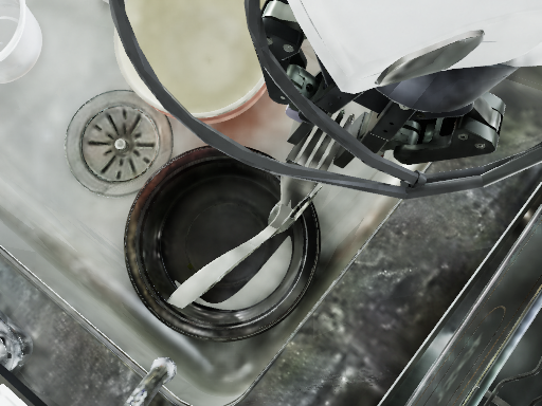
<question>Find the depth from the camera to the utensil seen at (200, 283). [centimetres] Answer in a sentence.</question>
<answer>In camera coordinates, the utensil seen at (200, 283) has a depth of 44.6 cm.</answer>
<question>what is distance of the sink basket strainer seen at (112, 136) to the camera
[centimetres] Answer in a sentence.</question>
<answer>The sink basket strainer seen at (112, 136) has a depth from the camera of 68.4 cm.</answer>
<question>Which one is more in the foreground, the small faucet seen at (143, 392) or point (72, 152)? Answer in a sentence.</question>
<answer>In the comparison between the small faucet seen at (143, 392) and point (72, 152), the closer to the camera is the small faucet seen at (143, 392).</answer>
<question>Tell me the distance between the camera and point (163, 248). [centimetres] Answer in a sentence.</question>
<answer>From the viewpoint of this photo, point (163, 248) is 64.1 cm away.</answer>
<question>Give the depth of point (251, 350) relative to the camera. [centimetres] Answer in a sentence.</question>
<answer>Seen from the camera, point (251, 350) lies at a depth of 61.8 cm.</answer>
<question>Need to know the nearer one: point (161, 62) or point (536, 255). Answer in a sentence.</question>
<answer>In this photo, of point (161, 62) and point (536, 255), the one closer to the camera is point (536, 255).</answer>
